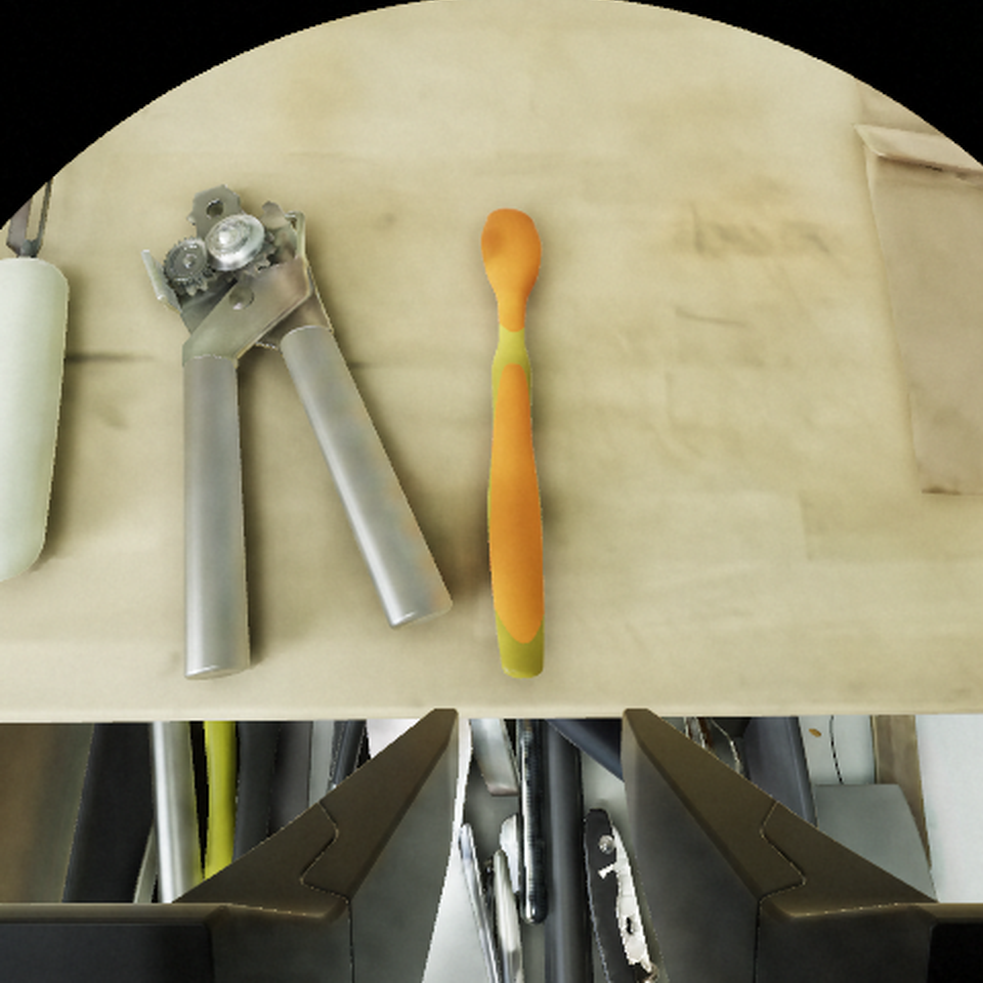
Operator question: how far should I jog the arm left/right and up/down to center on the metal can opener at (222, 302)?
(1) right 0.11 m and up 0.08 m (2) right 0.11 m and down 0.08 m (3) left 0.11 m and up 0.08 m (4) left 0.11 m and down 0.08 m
(3)

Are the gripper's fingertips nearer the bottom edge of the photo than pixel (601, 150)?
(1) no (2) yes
(2)

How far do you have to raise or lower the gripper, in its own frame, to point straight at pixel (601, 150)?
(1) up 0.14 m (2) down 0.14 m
(1)

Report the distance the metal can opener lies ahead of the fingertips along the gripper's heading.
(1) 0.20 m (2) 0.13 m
(2)

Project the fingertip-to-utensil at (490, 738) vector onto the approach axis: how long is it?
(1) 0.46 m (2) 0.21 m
(2)

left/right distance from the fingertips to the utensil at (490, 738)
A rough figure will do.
Left 0.02 m.

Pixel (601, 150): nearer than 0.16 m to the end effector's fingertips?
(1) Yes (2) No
(2)

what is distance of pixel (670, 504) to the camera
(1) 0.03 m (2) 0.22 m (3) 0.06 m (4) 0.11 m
(2)

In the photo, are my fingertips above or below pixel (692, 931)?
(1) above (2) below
(1)

